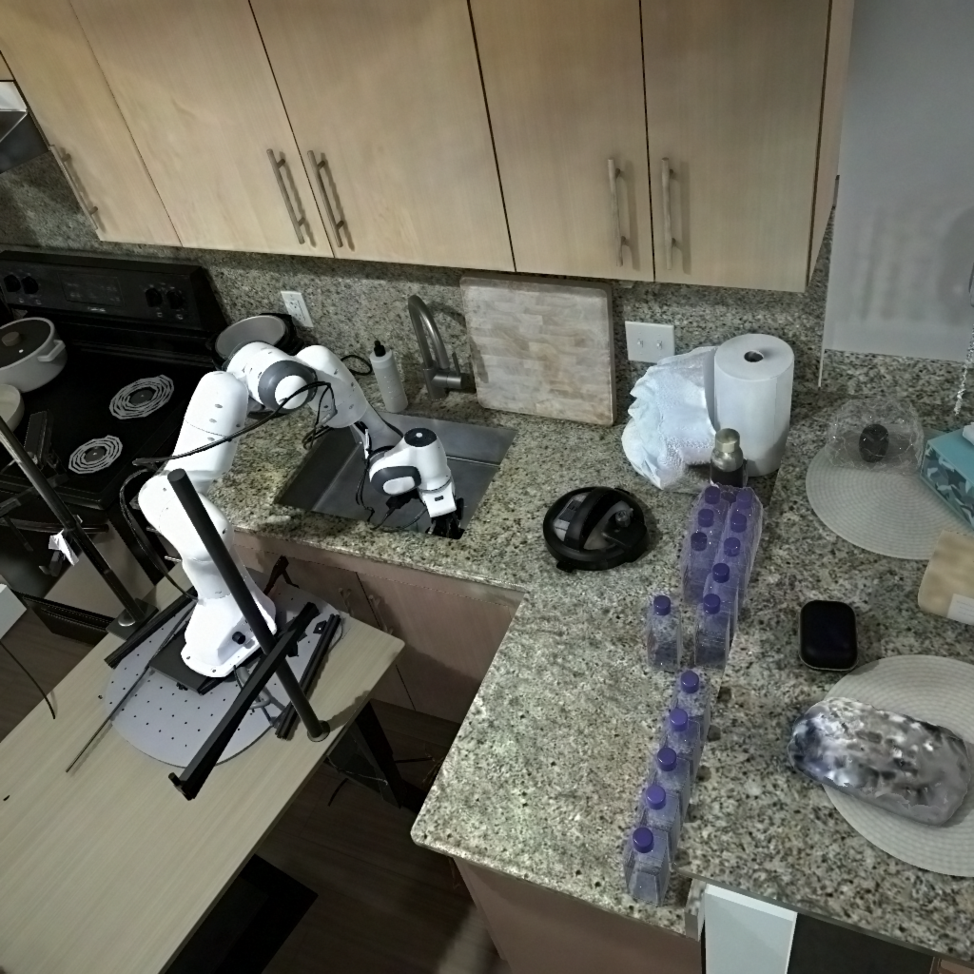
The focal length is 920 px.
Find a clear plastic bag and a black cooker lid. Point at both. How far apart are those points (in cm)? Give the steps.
Clear plastic bag: pixel (886, 445), depth ≈ 182.2 cm
Black cooker lid: pixel (577, 515), depth ≈ 197.3 cm
Gap in the image plane ≈ 61.3 cm
Depth gap = 197.3 − 182.2 = 15.1 cm
Total distance = √(gap in the image plane² + depth gap²) = √(61.3² + 15.1²) = 63.1 cm
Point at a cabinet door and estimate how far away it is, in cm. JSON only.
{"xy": [56, 87], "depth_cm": 189.9}
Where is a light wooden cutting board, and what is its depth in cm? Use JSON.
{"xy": [531, 325], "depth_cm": 219.7}
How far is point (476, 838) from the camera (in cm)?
161.1
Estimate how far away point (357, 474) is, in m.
2.572
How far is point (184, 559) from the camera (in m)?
1.813
